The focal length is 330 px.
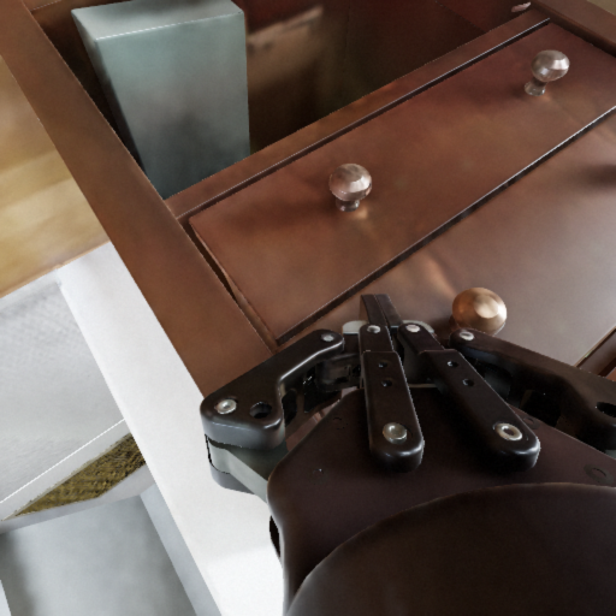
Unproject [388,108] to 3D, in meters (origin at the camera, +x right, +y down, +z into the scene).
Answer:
(0.062, -0.153, 0.250)

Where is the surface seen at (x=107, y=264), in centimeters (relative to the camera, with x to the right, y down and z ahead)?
(-42.0, -9.2, 68.3)

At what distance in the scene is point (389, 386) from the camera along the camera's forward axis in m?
0.088

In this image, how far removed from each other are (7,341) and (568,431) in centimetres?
98.8

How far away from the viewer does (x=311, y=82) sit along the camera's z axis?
0.540 meters

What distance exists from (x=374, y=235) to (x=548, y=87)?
0.667ft

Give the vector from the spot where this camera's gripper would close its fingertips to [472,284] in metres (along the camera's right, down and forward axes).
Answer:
(0.060, -0.015, 0.013)

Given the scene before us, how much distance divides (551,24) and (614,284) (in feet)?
0.864

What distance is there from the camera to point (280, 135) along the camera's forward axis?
23.10 inches

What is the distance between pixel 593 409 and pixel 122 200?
245 mm

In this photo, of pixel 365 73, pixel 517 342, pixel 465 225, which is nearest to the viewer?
pixel 517 342

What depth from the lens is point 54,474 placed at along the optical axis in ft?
4.724

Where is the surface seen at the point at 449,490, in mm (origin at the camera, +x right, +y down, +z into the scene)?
(29, 38, 67)

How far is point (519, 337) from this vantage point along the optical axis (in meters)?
0.173

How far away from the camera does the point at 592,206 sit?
20.7 cm

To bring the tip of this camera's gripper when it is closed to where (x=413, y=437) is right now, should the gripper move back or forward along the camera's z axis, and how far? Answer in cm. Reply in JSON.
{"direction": "back", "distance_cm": 10.1}

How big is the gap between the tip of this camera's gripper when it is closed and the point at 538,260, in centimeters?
10.8

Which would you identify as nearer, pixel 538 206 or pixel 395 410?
pixel 395 410

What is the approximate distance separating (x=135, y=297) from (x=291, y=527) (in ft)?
2.251

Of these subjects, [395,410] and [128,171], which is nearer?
[395,410]

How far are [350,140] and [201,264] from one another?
139 millimetres

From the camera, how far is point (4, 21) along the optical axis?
0.922 feet

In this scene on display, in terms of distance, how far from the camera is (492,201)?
20.9 cm

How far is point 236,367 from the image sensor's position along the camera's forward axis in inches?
6.45

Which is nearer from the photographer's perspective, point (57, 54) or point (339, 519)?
point (339, 519)

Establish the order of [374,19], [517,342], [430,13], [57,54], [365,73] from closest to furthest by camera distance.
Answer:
[517,342], [57,54], [430,13], [374,19], [365,73]

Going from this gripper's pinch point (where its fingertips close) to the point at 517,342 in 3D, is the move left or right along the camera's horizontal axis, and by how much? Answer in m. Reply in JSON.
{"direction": "right", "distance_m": 0.077}
